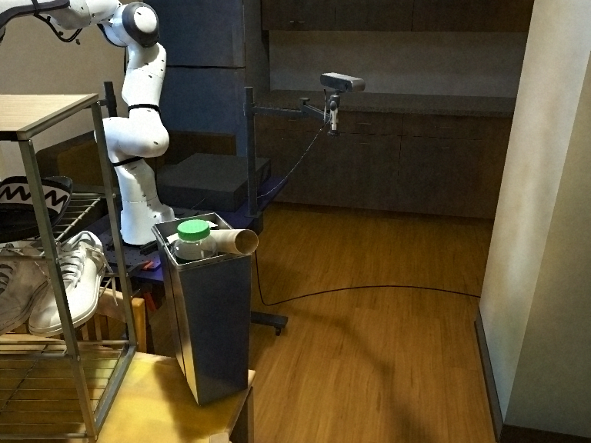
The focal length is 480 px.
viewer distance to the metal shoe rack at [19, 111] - 80.8 cm
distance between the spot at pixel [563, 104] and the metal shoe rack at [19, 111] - 143.4 cm
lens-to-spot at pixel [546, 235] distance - 149.9 cm
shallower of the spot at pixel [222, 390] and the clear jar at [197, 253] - the clear jar at [197, 253]
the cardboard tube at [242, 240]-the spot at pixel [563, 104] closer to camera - the cardboard tube at [242, 240]
